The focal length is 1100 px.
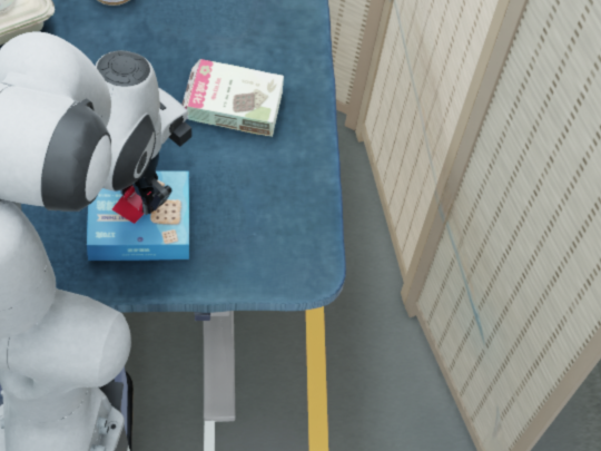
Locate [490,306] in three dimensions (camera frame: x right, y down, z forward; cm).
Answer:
(37.0, 15.8, 212.9)

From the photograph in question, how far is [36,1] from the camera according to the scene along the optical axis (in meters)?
1.94

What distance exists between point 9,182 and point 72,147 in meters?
0.07

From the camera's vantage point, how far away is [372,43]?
2.56m

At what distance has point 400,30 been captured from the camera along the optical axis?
7.739ft

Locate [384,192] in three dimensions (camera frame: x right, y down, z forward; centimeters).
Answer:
(20.5, -8.1, 267.5)

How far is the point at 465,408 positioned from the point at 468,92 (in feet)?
2.59

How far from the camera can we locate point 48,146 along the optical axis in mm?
1048

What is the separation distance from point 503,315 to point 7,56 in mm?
1213

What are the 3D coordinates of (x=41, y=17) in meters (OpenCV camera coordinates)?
(-0.443, -0.356, 1.931)

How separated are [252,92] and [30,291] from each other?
2.708 feet

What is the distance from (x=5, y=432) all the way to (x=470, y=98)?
3.174ft

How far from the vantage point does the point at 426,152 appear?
2282mm

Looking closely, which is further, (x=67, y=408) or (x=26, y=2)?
(x=26, y=2)

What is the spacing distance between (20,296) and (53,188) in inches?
6.00

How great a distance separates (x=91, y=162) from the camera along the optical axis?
106.4 cm

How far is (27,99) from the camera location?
1.07 meters

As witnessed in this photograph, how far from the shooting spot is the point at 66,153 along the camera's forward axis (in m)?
1.05

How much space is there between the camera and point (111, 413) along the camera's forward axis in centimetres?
164.0
